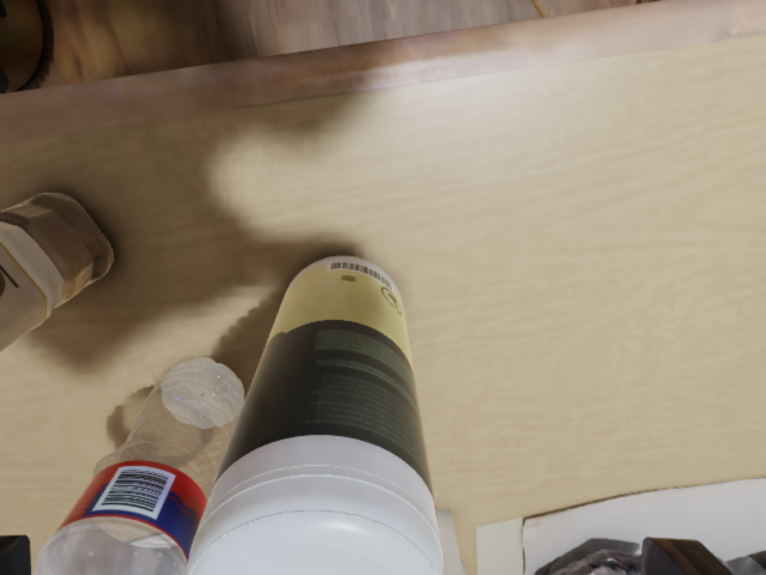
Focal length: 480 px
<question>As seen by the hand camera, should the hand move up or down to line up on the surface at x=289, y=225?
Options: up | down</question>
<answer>up</answer>
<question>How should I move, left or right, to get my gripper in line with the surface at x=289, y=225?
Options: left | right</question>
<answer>left</answer>
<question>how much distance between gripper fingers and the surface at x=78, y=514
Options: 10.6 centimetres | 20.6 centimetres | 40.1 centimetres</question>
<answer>20.6 centimetres</answer>
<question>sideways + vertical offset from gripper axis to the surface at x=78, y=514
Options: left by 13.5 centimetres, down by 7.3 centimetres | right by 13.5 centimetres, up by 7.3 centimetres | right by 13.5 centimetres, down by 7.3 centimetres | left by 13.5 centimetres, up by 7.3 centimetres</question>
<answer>left by 13.5 centimetres, down by 7.3 centimetres</answer>
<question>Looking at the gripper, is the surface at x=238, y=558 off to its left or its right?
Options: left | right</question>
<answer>left</answer>
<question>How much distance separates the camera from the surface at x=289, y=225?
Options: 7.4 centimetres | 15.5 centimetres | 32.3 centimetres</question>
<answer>32.3 centimetres</answer>
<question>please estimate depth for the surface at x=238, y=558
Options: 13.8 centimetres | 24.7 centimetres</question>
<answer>13.8 centimetres</answer>
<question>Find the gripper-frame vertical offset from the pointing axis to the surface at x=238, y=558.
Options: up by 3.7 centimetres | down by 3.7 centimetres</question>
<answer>down by 3.7 centimetres</answer>
